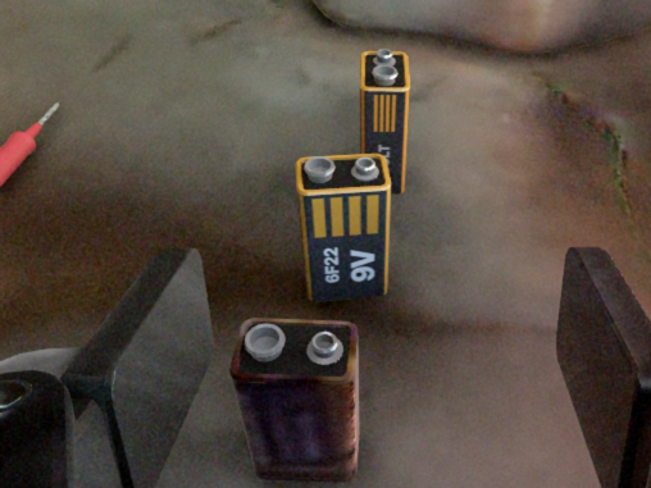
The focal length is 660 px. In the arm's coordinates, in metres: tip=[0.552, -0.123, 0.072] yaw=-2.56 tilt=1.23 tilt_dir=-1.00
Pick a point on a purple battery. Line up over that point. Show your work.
Purple battery: pixel (294, 401)
Going straight down, the gripper lands at: (379, 478)
Offset right in the picture ≈ -0.018 m
Offset up in the picture ≈ -0.002 m
Picture right, in the arm's axes = (cos(yaw), sin(yaw)) = (cos(-2.56), sin(-2.56)) = (-0.836, -0.549)
Picture up, in the arm's axes = (-sin(yaw), cos(yaw)) = (0.549, -0.836)
Move = offset right * picture right + offset up * picture up = -0.018 * (-0.836, -0.549) + (-0.002) * (0.549, -0.836) = (0.014, 0.012) m
Goal = tip + move = (0.552, -0.123) + (0.014, 0.012) = (0.566, -0.111) m
Distance to move = sqrt(0.014^2 + 0.012^2) = 0.018 m
Lined up to begin with (within 0.02 m)? 0.018 < 0.02, so yes
